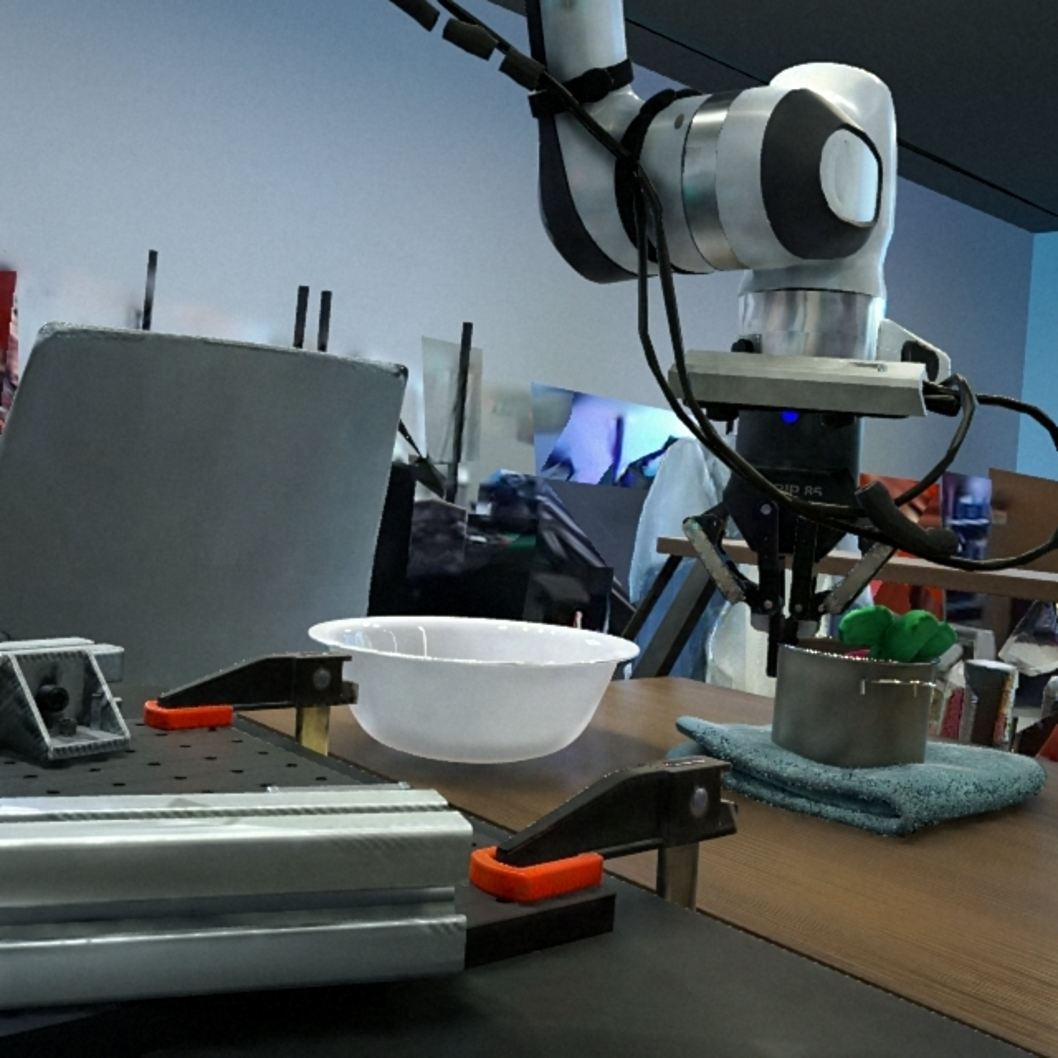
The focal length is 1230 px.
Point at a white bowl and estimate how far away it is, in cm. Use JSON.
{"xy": [521, 673], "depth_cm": 69.7}
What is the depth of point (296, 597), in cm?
139.0
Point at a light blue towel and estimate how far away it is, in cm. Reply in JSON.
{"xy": [954, 781], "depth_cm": 66.8}
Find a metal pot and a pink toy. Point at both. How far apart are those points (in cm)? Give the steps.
Metal pot: at (886, 729), depth ≈ 69.0 cm
Pink toy: at (931, 642), depth ≈ 70.2 cm
Offset across the image ≈ 5.6 cm
Depth offset = 70.2 − 69.0 = 1.2 cm
Straight-line distance = √(offset across the image² + depth offset²) = √(5.6² + 1.2²) = 5.7 cm
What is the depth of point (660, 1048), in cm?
31.2
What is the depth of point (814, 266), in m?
0.69
